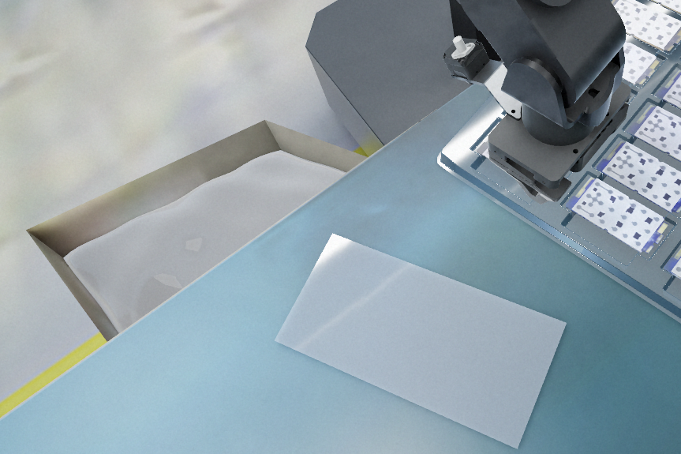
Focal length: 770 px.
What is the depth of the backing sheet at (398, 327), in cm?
76.1
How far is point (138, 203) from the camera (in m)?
1.21
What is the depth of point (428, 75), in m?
1.47
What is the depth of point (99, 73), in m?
1.93
